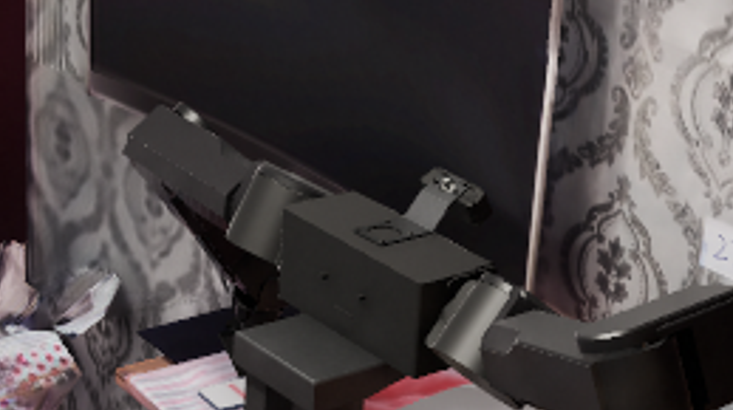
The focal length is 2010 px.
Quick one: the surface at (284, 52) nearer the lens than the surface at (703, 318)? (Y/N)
N
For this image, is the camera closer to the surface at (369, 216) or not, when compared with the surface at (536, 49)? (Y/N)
Y
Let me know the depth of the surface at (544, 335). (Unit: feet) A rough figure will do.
About 6 feet
